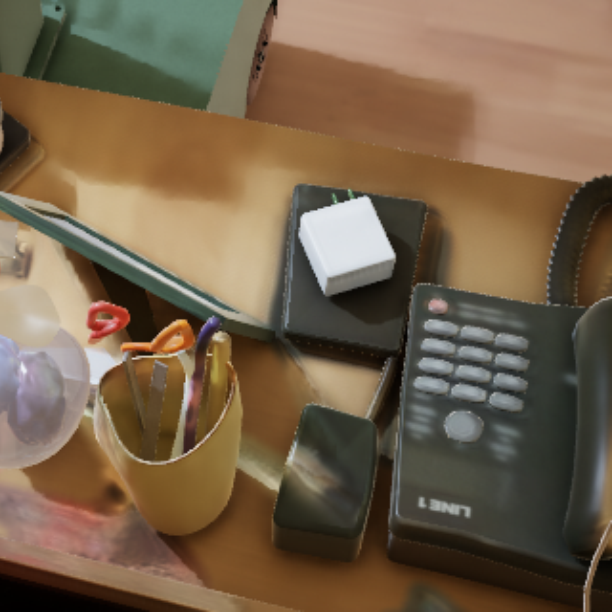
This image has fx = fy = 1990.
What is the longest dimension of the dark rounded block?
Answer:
The true length of the dark rounded block, not its pixel size, is 10 centimeters.
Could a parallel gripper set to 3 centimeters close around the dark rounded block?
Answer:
no
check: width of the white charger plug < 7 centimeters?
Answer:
yes
